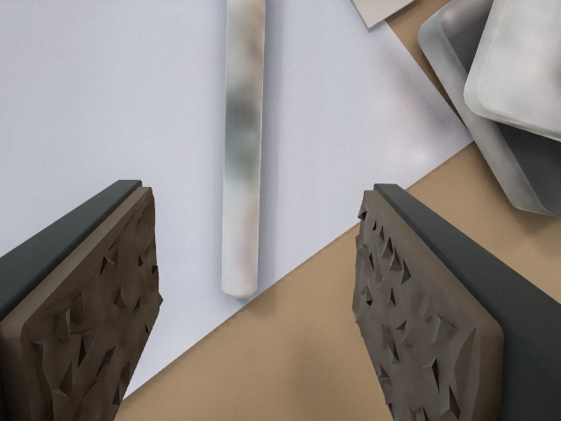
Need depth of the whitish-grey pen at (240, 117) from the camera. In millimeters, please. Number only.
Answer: 120
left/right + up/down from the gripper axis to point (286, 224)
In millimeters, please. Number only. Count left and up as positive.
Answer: [-8, -13]
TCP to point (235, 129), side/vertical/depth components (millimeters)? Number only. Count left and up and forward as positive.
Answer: [6, 16, 45]
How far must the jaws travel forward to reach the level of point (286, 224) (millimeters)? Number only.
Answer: 51
